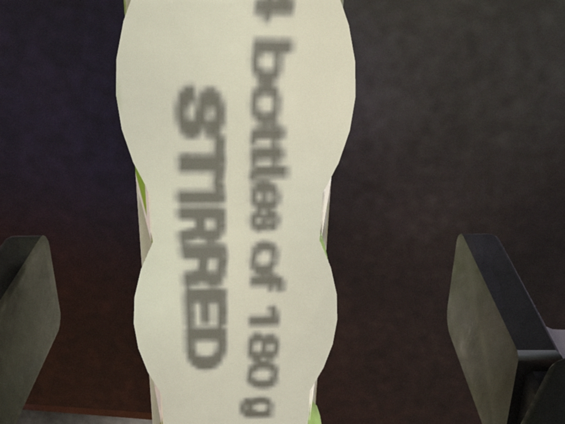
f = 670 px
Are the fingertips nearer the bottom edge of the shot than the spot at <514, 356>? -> no
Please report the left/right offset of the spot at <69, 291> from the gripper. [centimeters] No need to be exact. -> 9 cm left
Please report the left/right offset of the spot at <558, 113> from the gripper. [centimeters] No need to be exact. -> 11 cm right
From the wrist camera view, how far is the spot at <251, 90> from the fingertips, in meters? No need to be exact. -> 0.04 m
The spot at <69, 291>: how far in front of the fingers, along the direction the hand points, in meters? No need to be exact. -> 0.13 m
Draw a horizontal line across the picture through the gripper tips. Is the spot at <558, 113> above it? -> yes
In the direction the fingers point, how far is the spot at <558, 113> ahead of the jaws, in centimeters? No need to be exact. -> 13 cm
